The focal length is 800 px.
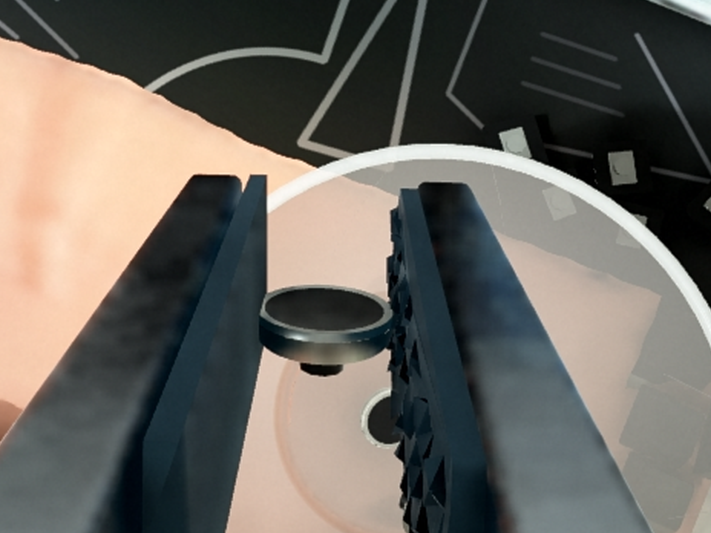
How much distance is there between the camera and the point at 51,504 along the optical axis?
0.04 m

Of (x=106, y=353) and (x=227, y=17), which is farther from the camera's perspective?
(x=227, y=17)

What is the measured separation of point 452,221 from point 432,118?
0.518 feet

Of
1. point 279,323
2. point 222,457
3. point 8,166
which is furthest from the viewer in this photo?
point 8,166

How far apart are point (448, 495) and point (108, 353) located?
24 mm

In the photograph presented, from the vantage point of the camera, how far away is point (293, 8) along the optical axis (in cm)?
23.8

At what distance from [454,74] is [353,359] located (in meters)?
0.17

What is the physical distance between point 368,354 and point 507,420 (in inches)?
1.58

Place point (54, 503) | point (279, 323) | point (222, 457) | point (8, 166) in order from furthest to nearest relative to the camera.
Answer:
point (8, 166) → point (279, 323) → point (222, 457) → point (54, 503)

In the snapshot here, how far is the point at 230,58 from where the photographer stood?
9.27 inches

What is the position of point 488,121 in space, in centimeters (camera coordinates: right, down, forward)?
(3.8, -4.2, 23.3)

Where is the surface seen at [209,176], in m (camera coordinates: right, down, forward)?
(-0.017, -0.010, 0.091)

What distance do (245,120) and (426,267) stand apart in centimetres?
17.2

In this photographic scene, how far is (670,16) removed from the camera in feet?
0.78

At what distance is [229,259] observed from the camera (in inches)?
2.68

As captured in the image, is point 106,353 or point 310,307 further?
point 310,307

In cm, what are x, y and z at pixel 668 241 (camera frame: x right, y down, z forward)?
(8.7, -0.7, 22.8)

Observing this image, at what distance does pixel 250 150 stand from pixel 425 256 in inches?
6.50

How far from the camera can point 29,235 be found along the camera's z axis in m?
0.23

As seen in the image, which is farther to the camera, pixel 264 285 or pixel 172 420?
pixel 264 285

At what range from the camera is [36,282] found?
22.5cm

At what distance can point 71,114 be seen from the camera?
23.2 centimetres

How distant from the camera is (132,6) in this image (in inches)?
9.36
